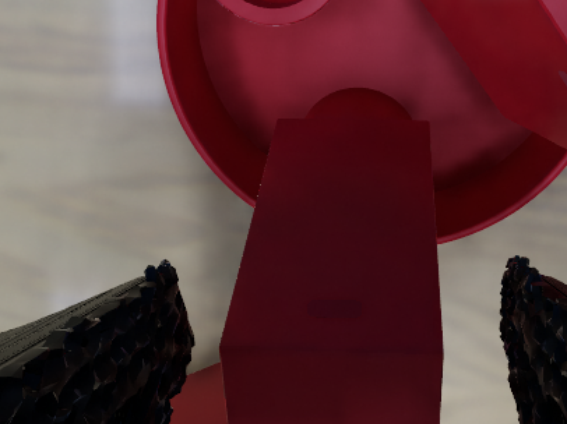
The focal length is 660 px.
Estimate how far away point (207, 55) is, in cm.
17.4
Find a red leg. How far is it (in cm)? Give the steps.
Position in the image: (356, 357)
Edges: (227, 313), (441, 317)
Size in pixels = sqrt((441 - 227)**2 + (317 - 313)**2) = 214 px
True size ~ 3.5 cm
Depth = focal length * true size / size in pixels = 660 * 3.5 / 214 = 10.8 cm
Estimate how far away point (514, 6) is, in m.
0.09
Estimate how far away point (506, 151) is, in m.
0.18
